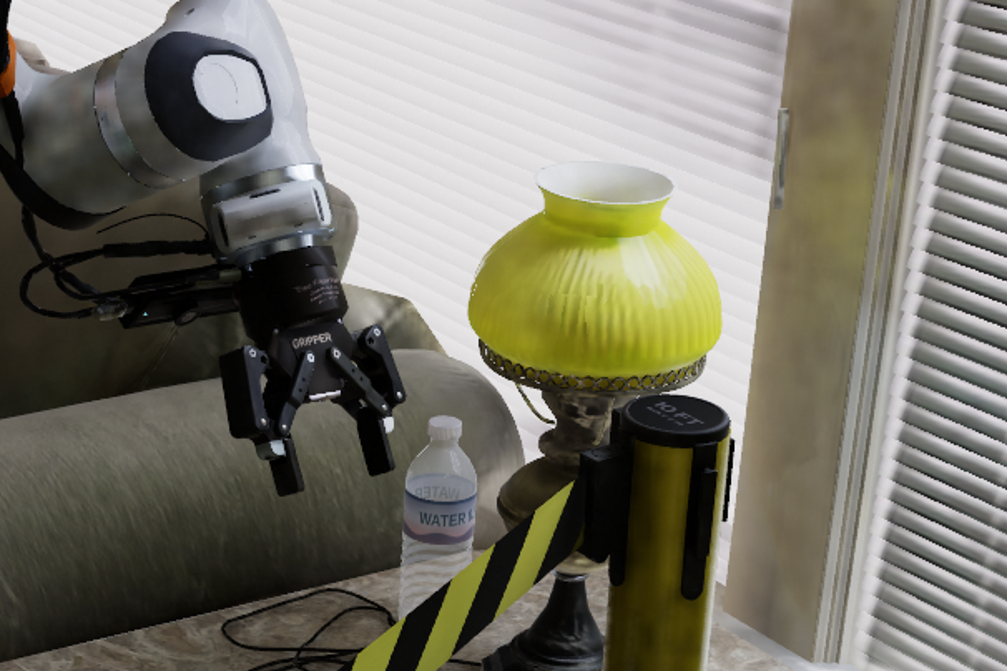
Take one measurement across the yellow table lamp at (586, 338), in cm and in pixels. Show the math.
Physical size ≈ 19.1 cm
Edge pixels: (480, 355), (722, 318)
Size in the image = √((722 - 480)² + (355 - 318)²) = 245 px
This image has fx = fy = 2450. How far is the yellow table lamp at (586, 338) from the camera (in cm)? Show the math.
Distance = focal length · physical size / size in the image = 2450 · 19.1 / 245 = 191.0 cm
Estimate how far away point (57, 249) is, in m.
2.41
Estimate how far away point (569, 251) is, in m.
1.89
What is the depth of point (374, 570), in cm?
234.7
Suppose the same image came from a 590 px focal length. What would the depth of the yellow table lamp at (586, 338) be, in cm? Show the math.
Distance = focal length · physical size / size in the image = 590 · 19.1 / 245 = 46.0 cm
